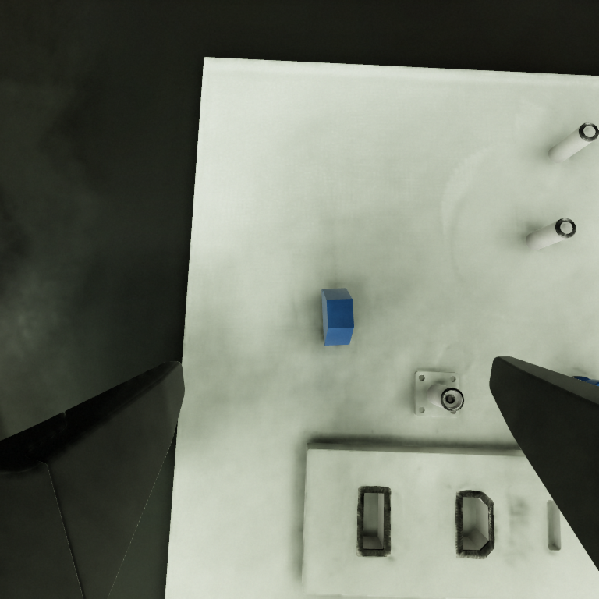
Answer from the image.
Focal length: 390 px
What's the spacing between the jaw tips and the small blue block near (332, 318)? approx. 2.5 cm
Tell me how to nudge the arm so it's aiming right at the spot at (537, 210). right 9.0 cm, up 3.9 cm
how far till the fingertips are even with the spot at (582, 311) approx. 5.1 cm
Measure the sideways offset of the spot at (582, 311) from the jaws. right 10.6 cm
